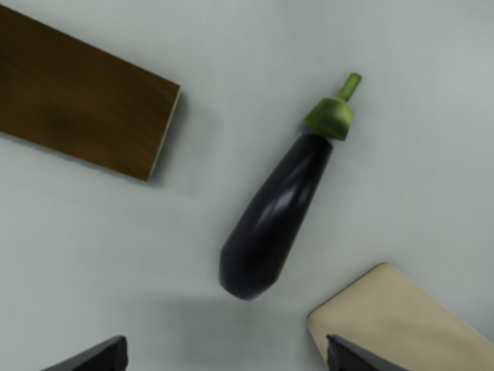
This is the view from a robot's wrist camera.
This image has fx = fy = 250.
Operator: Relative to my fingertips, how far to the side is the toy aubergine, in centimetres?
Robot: right by 2.8 cm
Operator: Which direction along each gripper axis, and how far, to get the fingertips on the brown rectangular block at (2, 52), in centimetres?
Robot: left by 11.8 cm, up by 14.1 cm and forward by 3.0 cm
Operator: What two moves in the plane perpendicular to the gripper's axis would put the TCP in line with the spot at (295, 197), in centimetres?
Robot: right by 4.3 cm and up by 6.2 cm
